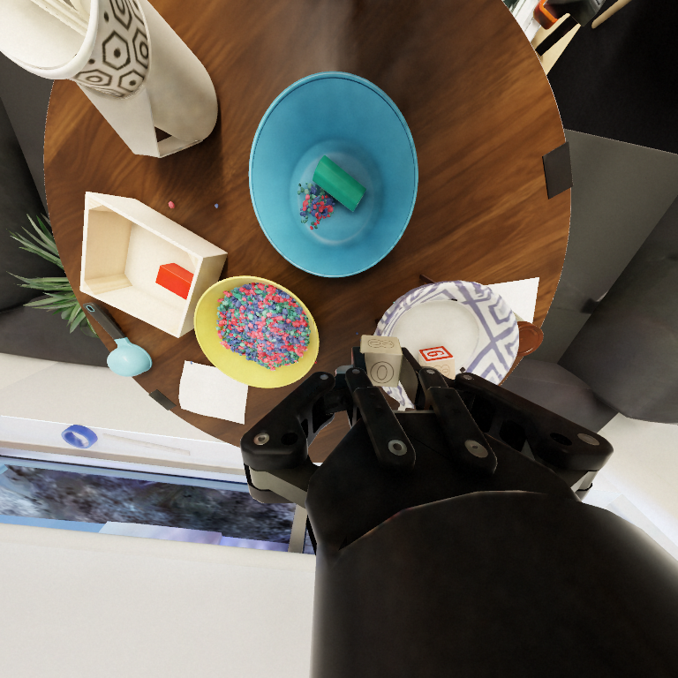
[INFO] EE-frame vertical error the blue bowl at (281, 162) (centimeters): up 17.2
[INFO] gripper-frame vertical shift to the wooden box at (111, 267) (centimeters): up 5.8
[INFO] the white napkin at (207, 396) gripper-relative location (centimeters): left 29.5, down 19.5, forward 21.8
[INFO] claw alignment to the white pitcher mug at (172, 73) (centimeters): left 17.0, up 21.8
